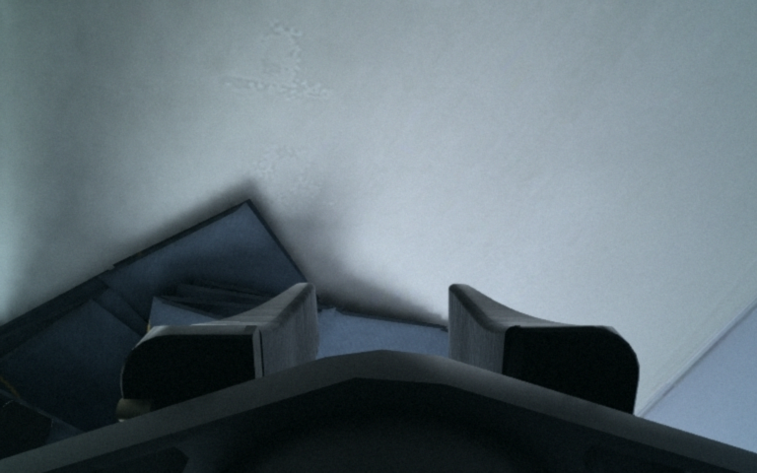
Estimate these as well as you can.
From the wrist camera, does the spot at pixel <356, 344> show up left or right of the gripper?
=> left
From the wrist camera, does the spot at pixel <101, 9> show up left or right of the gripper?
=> left
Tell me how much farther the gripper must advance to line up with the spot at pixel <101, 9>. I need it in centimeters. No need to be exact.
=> 8
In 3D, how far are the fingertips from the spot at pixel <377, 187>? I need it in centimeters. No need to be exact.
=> 13
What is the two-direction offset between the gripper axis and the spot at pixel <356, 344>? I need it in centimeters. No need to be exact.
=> left: 1, down: 9
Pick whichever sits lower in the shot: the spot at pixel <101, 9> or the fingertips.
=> the fingertips
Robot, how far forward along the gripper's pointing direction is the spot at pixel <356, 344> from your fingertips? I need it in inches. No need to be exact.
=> 6
